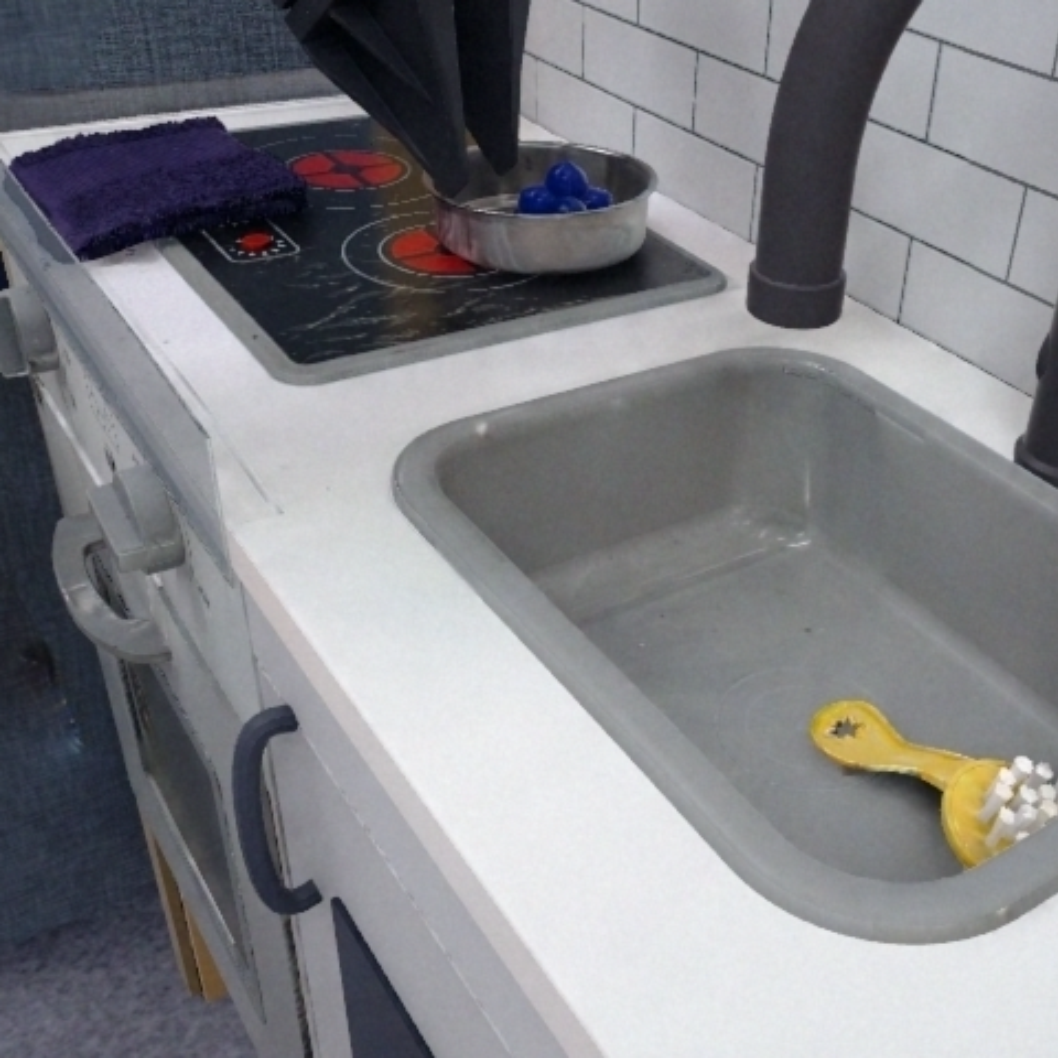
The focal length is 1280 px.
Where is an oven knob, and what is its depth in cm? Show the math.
Pixel: (146, 541)
Opposite edges: (115, 471), (160, 571)
Span in pixels = √((160 - 115)² + (571 - 471)²) = 110 px
True span ≈ 4.0 cm
Distance from the camera = focal length · true span / span in pixels = 1280 · 4.0 / 110 = 46.5 cm
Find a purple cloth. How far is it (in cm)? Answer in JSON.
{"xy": [206, 168], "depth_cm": 56.2}
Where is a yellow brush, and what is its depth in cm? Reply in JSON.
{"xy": [1001, 799], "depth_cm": 35.2}
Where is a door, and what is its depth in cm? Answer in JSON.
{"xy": [342, 889], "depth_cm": 41.8}
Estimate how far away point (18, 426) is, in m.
0.80
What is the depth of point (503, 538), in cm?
44.4
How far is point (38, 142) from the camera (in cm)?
63.6
